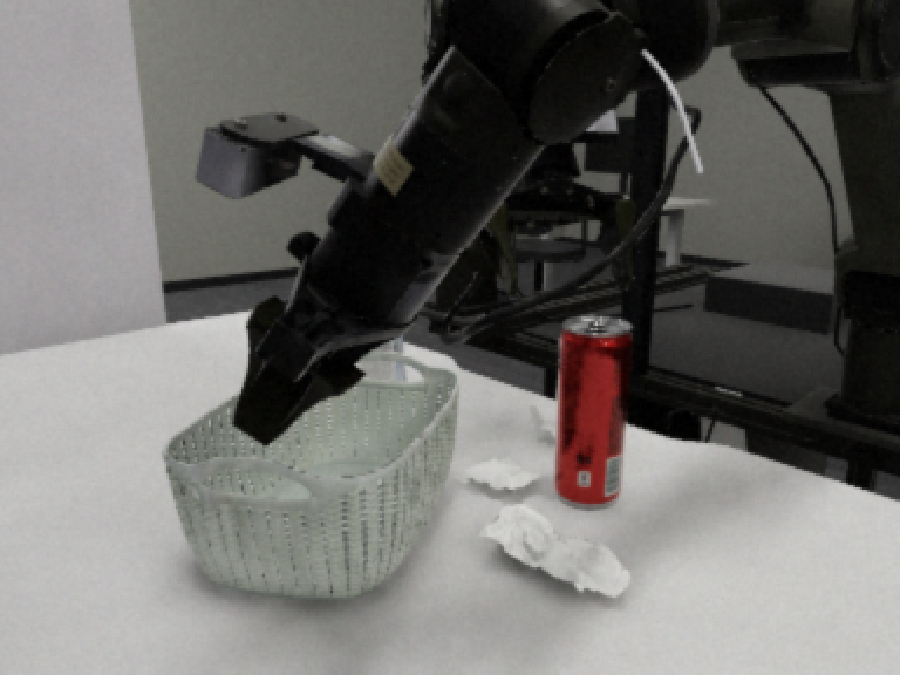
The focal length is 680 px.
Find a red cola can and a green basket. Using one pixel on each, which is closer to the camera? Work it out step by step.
Red cola can: at (603, 437), depth ~ 52.2 cm
Green basket: at (315, 554), depth ~ 39.8 cm
Depths: 39.8 < 52.2
Closer: green basket
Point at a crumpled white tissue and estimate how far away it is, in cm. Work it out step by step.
Location: (575, 563)
Edges: (494, 520), (627, 585)
Apparent size = sqrt((627 - 494)**2 + (585 - 520)**2) = 148 px
Real size ~ 9.8 cm
Depth = focal length * real size / apparent size = 680 * 9.8 / 148 = 45.0 cm
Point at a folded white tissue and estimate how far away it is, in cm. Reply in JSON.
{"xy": [491, 469], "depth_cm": 58.1}
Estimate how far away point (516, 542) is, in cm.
46.4
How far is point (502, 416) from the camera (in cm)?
72.5
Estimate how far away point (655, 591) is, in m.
0.45
